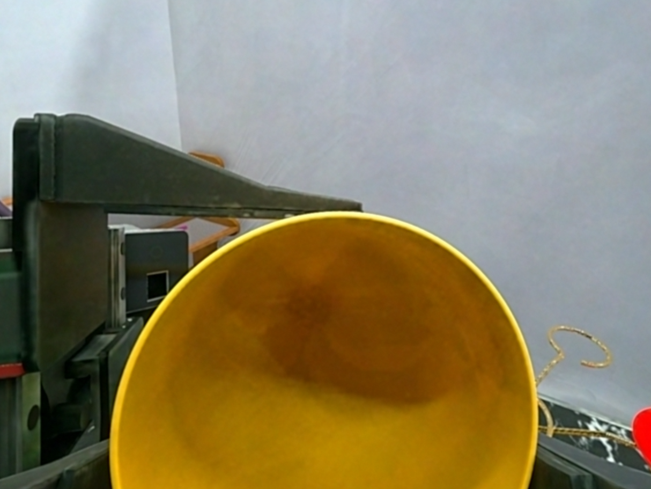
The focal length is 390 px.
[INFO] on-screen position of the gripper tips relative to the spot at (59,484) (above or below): above
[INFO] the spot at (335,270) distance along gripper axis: 6.4 cm
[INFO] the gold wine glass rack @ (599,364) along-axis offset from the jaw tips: 16.1 cm
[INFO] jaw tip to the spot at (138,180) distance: 7.9 cm
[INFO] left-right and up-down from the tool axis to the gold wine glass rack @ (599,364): right by 21.2 cm, then down by 16.1 cm
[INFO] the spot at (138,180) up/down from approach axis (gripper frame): up by 6.2 cm
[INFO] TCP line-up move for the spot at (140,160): left by 4.7 cm, then up by 6.6 cm
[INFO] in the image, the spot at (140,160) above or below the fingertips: above
